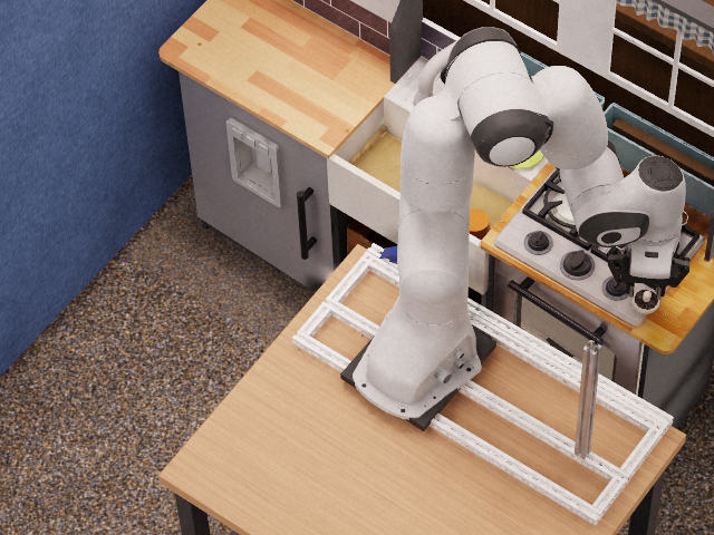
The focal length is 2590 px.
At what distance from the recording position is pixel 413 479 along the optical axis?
4.18 metres

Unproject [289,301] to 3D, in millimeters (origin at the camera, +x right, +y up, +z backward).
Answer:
(-131, -66, -5006)

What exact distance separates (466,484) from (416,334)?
25.4cm

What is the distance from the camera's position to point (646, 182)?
13.131 ft

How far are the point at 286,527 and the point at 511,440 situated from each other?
0.40m

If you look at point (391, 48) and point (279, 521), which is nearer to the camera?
point (279, 521)

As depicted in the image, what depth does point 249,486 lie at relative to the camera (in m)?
4.18

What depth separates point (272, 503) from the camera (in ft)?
13.65

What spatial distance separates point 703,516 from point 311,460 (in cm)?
88.9

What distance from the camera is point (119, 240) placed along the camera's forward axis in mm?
5019

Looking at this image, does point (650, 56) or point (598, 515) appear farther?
point (650, 56)

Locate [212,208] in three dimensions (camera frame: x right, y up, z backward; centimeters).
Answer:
(-27.9, 11.3, -499.7)

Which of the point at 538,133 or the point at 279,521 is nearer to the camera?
the point at 538,133

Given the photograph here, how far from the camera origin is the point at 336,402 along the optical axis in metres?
4.26

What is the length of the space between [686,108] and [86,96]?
1063mm

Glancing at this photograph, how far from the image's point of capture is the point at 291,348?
4322 mm

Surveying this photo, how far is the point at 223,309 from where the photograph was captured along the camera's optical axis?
5.00 metres
